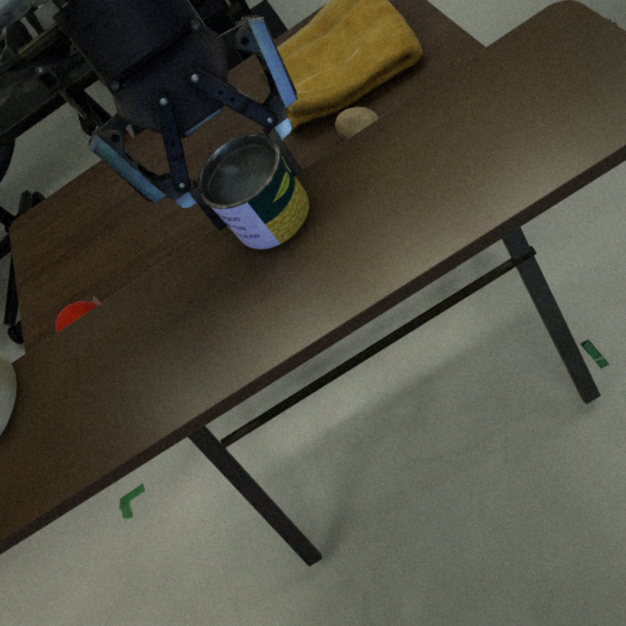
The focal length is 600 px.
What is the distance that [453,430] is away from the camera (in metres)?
1.193

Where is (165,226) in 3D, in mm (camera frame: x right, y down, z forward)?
(-178, -104, 724)

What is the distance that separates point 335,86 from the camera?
675 millimetres

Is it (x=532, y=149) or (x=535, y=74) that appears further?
(x=535, y=74)

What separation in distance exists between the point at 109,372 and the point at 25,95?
621 millimetres

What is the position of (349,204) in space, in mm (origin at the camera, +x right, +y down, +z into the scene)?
(27, -81, 450)

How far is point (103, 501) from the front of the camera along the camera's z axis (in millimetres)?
1451

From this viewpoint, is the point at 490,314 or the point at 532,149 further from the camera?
the point at 490,314

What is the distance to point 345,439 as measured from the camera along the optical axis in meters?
1.276

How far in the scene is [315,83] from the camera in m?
0.705

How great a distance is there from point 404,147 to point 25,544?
4.806ft

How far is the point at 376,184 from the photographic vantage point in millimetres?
449

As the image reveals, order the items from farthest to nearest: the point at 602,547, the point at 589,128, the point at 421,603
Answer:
the point at 421,603 → the point at 602,547 → the point at 589,128

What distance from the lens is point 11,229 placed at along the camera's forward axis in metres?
0.853

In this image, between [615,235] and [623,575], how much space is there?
656 mm

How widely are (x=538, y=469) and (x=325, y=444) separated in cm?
42.9

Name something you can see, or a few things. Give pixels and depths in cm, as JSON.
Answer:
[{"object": "corn can", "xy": [233, 174], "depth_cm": 43.7}]

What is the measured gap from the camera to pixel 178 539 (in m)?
1.323
